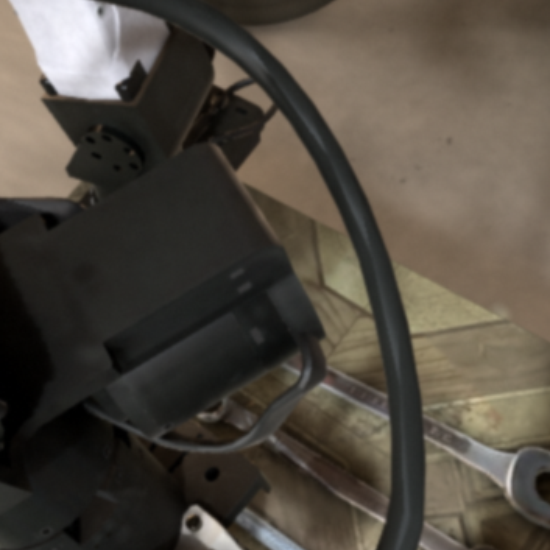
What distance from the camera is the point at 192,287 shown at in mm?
191

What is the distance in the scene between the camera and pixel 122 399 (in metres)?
0.21

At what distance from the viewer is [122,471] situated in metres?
0.25

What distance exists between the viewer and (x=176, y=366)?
21.1 cm

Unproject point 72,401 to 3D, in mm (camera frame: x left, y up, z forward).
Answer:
(48, -30, 190)

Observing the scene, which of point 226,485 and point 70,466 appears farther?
point 226,485

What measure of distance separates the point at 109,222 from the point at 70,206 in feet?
0.06

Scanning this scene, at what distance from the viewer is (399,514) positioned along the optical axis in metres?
0.22

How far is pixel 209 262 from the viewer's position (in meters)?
0.19

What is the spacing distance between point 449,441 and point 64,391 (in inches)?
13.12

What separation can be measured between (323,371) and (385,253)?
4.3 centimetres

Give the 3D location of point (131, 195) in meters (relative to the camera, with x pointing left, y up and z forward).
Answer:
(0.036, 0.020, 0.205)

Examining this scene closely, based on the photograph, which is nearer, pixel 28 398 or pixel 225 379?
pixel 28 398

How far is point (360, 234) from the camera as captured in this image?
0.24 meters

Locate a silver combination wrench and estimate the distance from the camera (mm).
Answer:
(460, 446), 474 mm

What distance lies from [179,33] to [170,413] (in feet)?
0.86

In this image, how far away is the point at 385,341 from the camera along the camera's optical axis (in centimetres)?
23.9

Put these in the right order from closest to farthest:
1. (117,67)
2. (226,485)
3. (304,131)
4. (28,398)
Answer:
(28,398)
(304,131)
(226,485)
(117,67)
